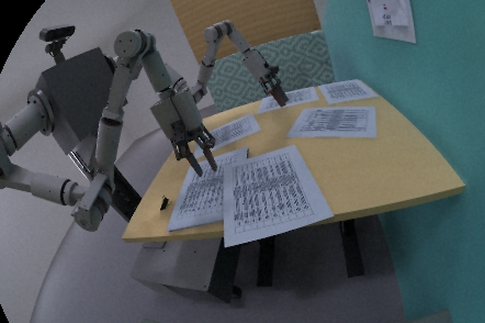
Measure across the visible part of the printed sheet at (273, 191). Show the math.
Real size ≈ 21.4 cm
Endpoints: (223, 207), (314, 180)
Size in the image = √((314 - 223)² + (207 - 180)²) = 95 px
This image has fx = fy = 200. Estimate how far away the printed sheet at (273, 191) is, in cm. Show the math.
Distance = focal length × real size / size in the image = 200 × 21.4 / 95 = 45.1 cm
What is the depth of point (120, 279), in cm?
135.7
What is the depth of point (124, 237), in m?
0.53
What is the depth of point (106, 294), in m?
1.26
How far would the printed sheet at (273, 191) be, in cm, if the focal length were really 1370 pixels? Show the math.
Distance = focal length × real size / size in the image = 1370 × 21.4 / 95 = 308.6 cm
